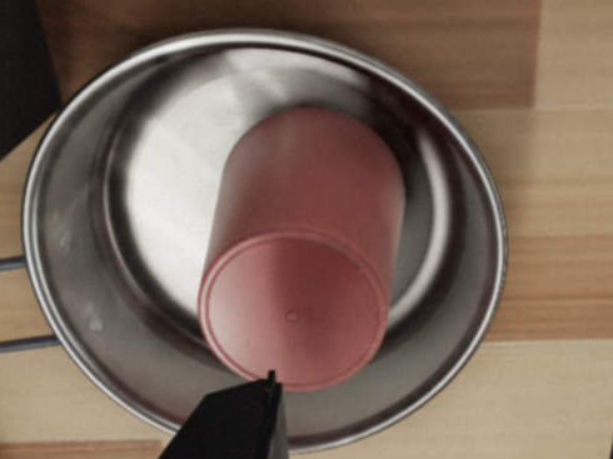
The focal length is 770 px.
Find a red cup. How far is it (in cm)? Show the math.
Location: (290, 206)
Edge pixels: (211, 231), (395, 267)
Size in the image = sqrt((395 - 211)**2 + (267 - 231)**2) = 187 px
True size ~ 3.3 cm
Distance from the camera = focal length * true size / size in the image = 770 * 3.3 / 187 = 13.6 cm
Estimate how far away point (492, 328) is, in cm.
19.9
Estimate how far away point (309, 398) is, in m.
0.19
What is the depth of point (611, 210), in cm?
18.3
